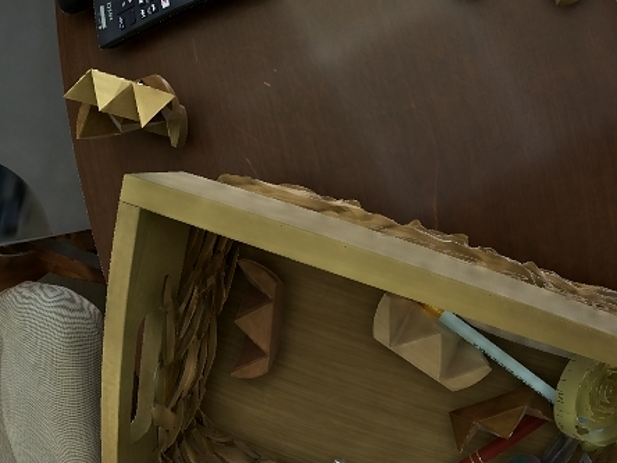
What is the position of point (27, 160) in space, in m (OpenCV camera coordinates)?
(-0.348, -0.093, 0.439)

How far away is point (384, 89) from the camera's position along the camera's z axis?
0.23 metres

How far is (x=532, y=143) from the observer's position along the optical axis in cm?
21.6

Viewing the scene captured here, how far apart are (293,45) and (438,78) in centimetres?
8.7

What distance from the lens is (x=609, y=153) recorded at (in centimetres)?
20.5

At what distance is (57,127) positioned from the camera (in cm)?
46.2

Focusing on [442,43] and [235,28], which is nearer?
[442,43]

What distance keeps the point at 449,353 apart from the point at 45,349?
467 millimetres

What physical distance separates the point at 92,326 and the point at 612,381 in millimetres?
523

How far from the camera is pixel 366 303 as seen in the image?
23.9 centimetres

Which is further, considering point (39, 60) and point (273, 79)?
point (39, 60)

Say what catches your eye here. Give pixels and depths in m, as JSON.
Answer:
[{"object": "yellow tape measure", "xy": [577, 395], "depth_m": 0.185}]

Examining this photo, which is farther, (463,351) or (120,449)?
(463,351)

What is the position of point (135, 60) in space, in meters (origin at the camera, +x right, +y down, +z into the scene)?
(-0.120, -0.121, 0.263)

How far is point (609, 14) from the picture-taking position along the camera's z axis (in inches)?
7.52

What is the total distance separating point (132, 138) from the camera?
0.27 metres

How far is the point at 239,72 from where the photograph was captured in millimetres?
248

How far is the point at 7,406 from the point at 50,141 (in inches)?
17.02
